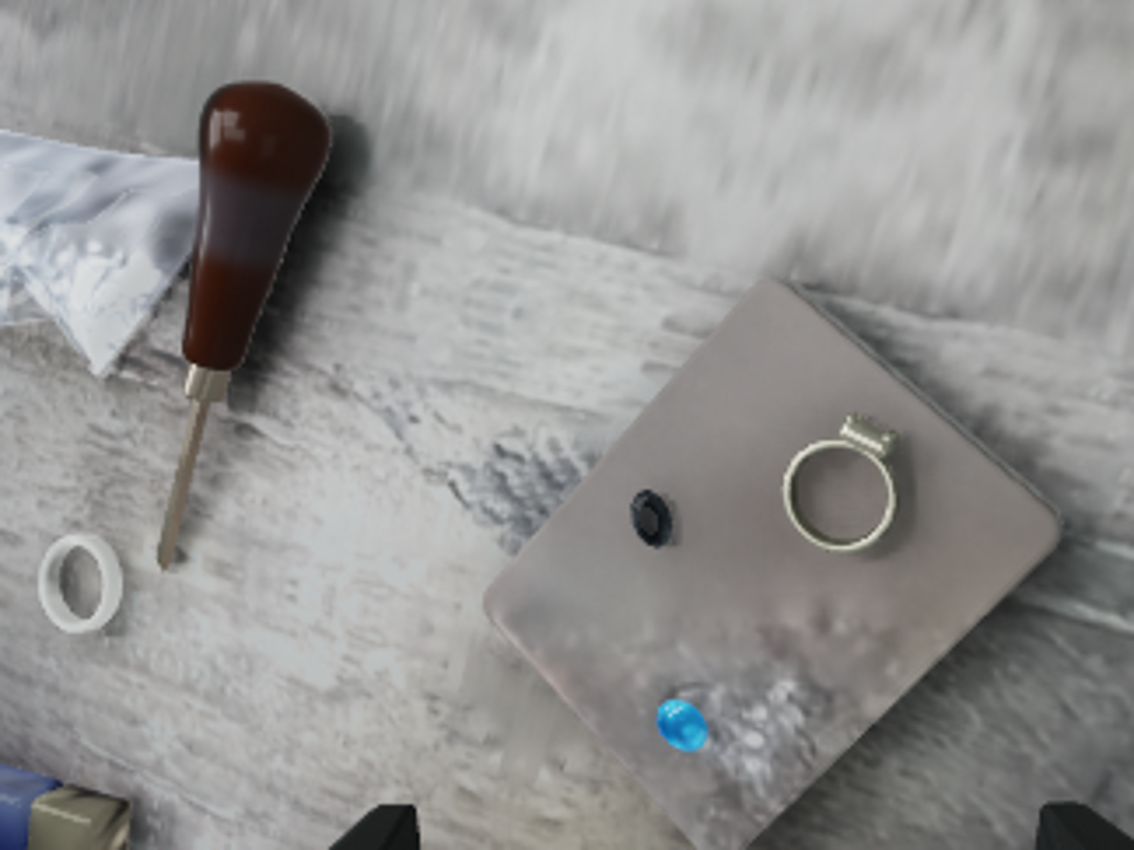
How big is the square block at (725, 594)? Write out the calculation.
Actual size: about 7.8 cm
Edges: (590, 730), (925, 395)
Size in pixels = sqrt((925 - 590)^2 + (730 - 395)^2) = 474 px
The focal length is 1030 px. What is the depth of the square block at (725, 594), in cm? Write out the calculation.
Distance = focal length * actual size / size in pixels = 1030 * 7.8 / 474 = 16.9 cm
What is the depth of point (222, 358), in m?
0.21
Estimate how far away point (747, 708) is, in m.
0.16
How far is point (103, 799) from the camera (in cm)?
22.0
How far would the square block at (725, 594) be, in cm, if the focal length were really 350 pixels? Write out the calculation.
Distance = focal length * actual size / size in pixels = 350 * 7.8 / 474 = 5.8 cm
